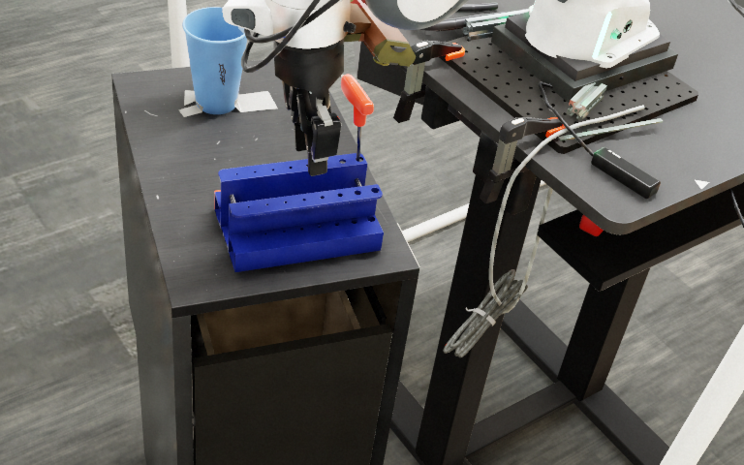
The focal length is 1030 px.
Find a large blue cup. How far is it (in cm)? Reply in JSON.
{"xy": [214, 51], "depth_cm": 140.1}
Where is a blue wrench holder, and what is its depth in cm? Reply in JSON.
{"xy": [256, 229], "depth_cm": 126.4}
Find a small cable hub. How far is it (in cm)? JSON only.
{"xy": [606, 164], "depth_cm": 145.7}
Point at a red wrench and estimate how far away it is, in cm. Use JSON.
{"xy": [362, 108], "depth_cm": 124.6}
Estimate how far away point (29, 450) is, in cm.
215.0
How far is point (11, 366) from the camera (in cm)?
230.8
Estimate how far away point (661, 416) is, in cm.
239.9
